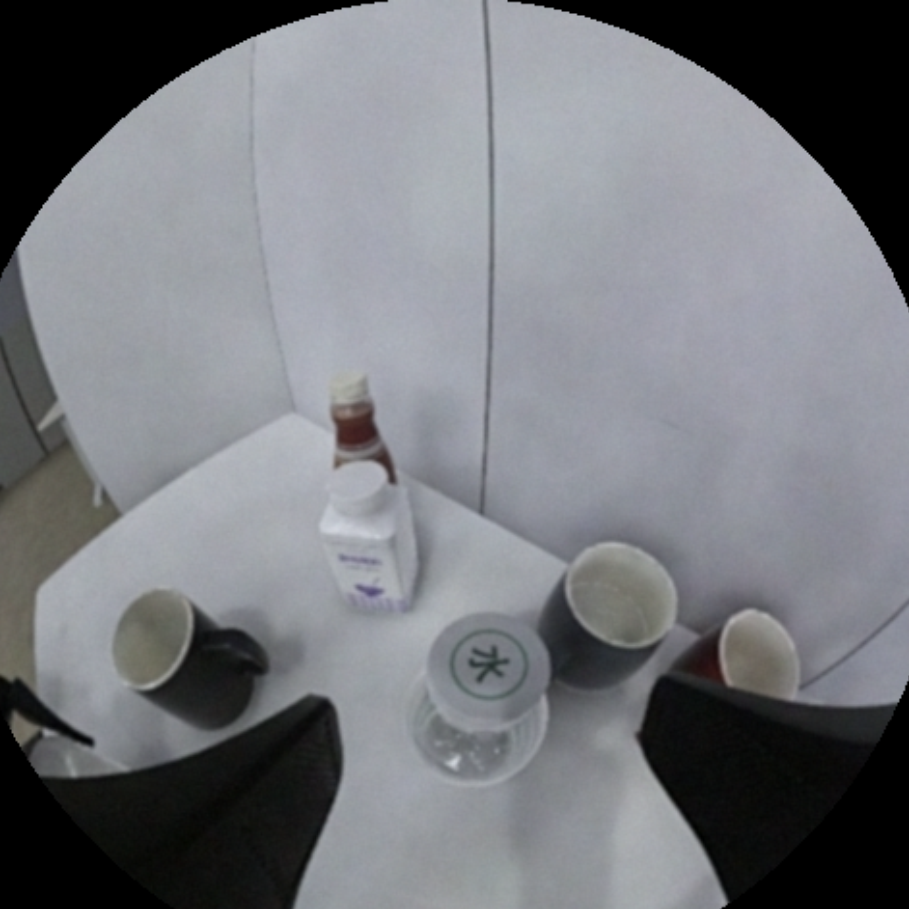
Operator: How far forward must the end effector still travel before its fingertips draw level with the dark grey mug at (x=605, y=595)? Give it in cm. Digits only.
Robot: 17.9
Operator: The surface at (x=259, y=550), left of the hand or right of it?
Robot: left
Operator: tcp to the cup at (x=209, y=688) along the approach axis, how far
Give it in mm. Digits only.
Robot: 104
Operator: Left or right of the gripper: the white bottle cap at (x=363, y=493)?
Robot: left
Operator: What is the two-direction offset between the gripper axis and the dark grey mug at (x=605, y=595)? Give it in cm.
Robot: 11.0 right and 2.3 down
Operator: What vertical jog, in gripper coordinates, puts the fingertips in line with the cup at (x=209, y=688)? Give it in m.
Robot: 0.075 down
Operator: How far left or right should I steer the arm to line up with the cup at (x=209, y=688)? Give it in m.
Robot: 0.172 left
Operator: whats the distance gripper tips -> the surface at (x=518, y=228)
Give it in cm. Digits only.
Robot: 25.4
